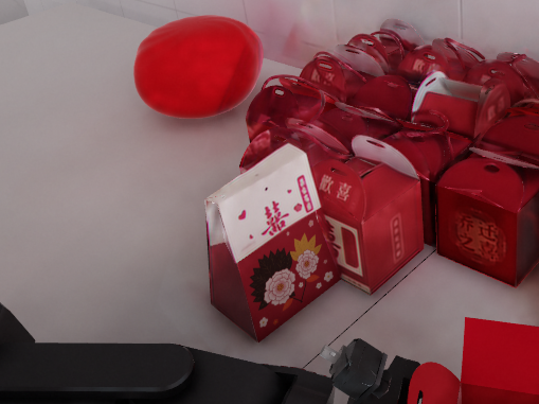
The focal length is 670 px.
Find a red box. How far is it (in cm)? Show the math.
Pixel: (366, 198)
Endpoints: (352, 158), (397, 272)
Size in the image = √((397 - 352)² + (272 - 158)²) = 123 px
Real size ≈ 13.5 cm
Depth = focal length × real size / size in the image = 670 × 13.5 / 123 = 73.5 cm
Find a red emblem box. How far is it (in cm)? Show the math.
Pixel: (482, 199)
Endpoints: (494, 279), (497, 152)
Size in the image = √((497 - 494)² + (279 - 152)²) = 127 px
Real size ≈ 13.0 cm
Depth = focal length × real size / size in the image = 670 × 13.0 / 127 = 68.6 cm
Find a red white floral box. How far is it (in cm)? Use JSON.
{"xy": [256, 235], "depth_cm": 62.9}
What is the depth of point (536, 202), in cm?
66.4
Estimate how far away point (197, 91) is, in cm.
102.7
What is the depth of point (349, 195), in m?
0.664
